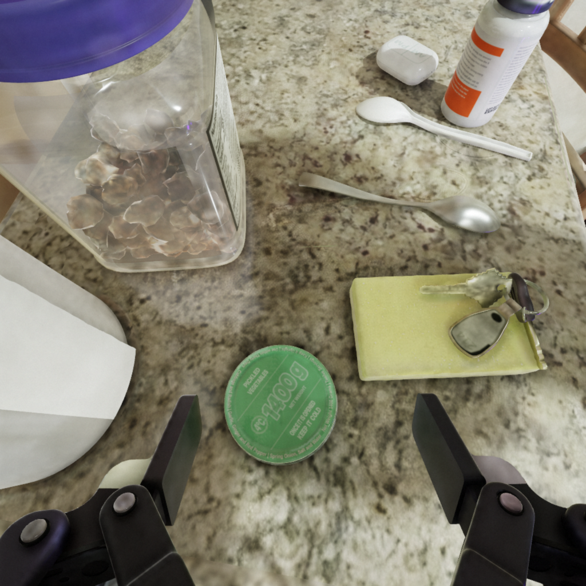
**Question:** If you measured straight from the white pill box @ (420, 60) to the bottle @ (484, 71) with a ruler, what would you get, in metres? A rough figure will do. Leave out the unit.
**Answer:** 0.08

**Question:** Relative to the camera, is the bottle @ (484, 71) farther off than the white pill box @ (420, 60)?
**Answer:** no

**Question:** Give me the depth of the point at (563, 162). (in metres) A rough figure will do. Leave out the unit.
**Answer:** 0.30

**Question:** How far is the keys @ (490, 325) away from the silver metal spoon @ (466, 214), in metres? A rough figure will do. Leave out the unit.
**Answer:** 0.10

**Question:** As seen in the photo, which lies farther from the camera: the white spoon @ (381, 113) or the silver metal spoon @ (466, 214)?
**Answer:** white spoon

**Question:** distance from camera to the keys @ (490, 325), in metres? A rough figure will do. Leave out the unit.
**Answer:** 0.20

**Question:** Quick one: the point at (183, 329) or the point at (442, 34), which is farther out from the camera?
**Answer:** point at (442, 34)

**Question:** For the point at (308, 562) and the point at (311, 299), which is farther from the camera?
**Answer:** point at (311, 299)

